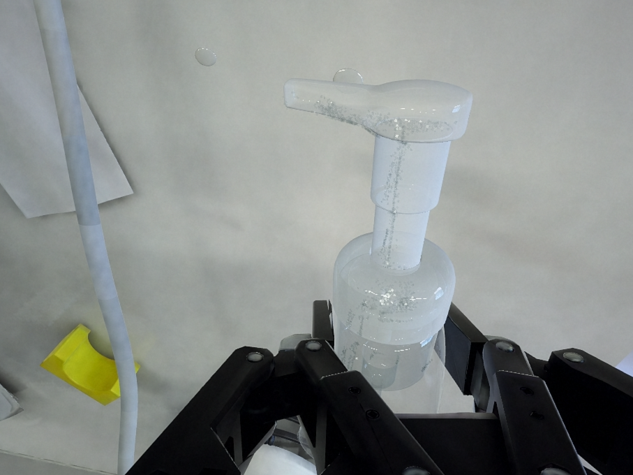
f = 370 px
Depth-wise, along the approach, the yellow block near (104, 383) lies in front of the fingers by 0.12 m.
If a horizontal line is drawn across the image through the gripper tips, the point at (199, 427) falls below it.
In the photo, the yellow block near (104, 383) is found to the left of the gripper.
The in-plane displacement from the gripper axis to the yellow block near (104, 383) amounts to 0.20 m left and 0.11 m down.
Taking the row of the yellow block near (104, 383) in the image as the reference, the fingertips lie above it.
